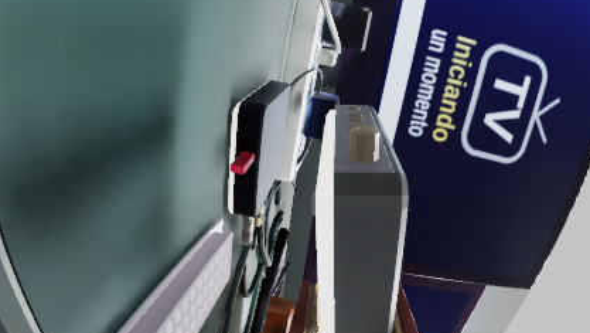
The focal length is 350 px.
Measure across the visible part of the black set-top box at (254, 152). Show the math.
True size ≈ 15.1 cm
Edges: (243, 243), (263, 85)
Apparent size = √((263 - 243)² + (243 - 85)²) = 159 px
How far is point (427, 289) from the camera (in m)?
0.73
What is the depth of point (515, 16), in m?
0.44
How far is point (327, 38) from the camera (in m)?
0.42
